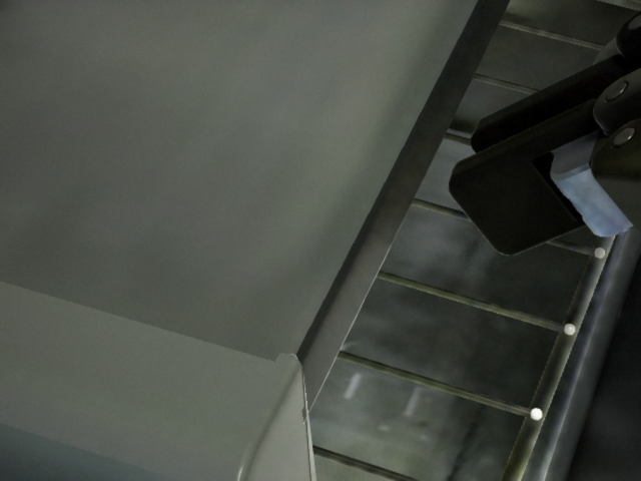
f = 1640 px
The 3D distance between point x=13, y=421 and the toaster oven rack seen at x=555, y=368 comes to 18.3 cm.
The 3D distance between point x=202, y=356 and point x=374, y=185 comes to 2.9 cm.
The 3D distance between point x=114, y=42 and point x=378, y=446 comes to 21.0 cm.
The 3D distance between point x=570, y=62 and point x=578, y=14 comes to 1.5 cm.
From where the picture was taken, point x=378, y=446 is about 37.5 cm away.
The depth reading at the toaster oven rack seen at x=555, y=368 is 31.0 cm.
